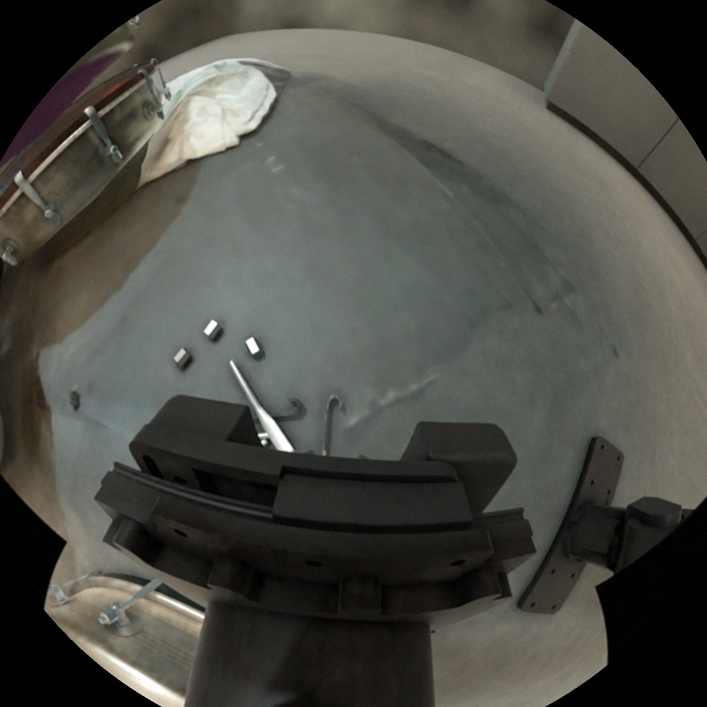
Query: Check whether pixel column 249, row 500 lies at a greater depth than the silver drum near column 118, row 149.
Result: no
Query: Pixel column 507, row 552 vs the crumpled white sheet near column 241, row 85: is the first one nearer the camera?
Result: yes
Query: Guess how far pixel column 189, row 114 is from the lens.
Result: 26.4 cm
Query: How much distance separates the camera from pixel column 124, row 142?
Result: 18.6 cm
